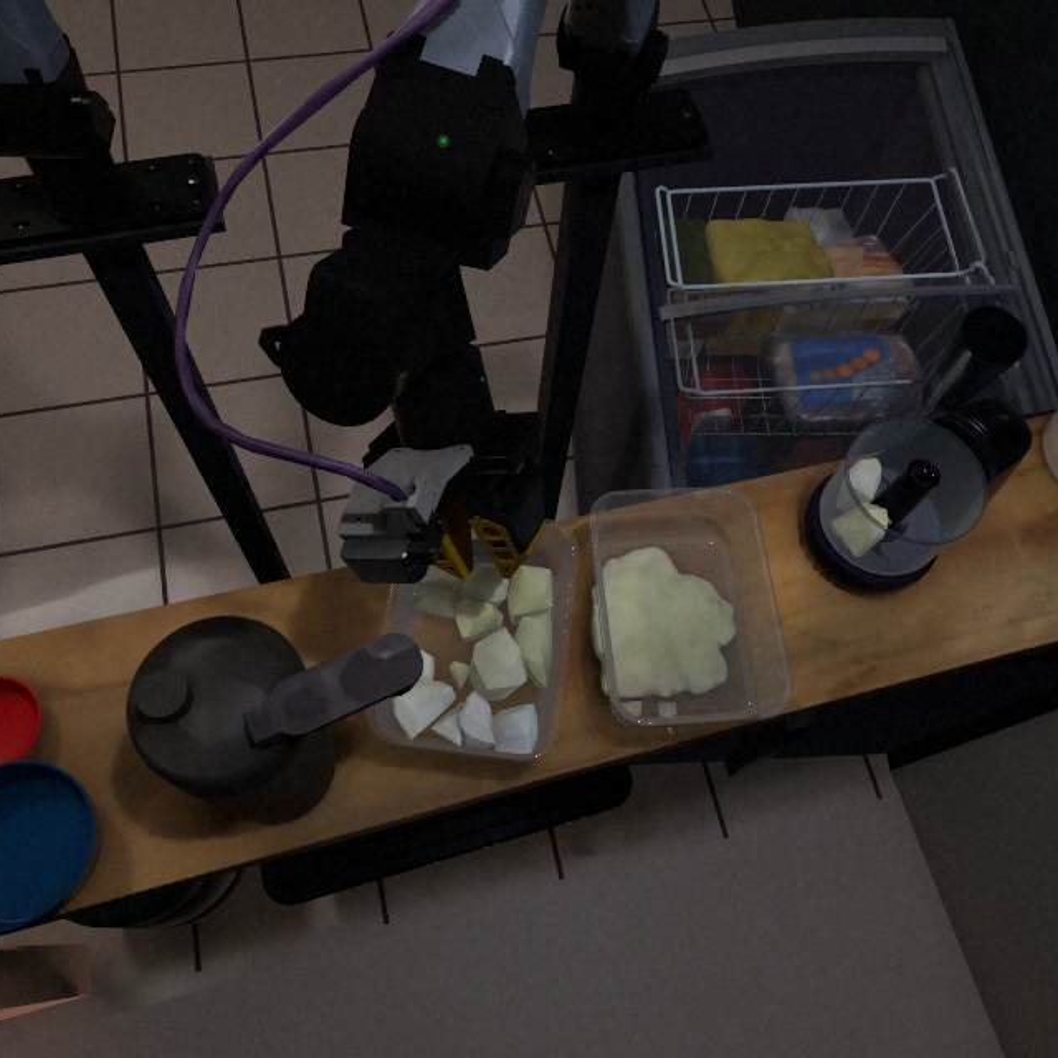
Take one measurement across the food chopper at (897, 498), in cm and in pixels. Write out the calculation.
Actual size ≈ 17.2 cm
Opposite edges: (825, 571), (996, 400)
Size in pixels = √((996 - 825)² + (571 - 400)²) = 242 px
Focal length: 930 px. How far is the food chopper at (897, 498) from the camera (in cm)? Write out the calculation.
Depth = focal length × actual size / size in pixels = 930 × 17.2 / 242 = 66.1 cm
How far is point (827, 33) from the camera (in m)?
1.451
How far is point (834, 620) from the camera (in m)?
0.709
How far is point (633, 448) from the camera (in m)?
1.332
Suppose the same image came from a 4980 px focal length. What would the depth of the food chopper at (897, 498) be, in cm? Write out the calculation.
Depth = focal length × actual size / size in pixels = 4980 × 17.2 / 242 = 354.0 cm
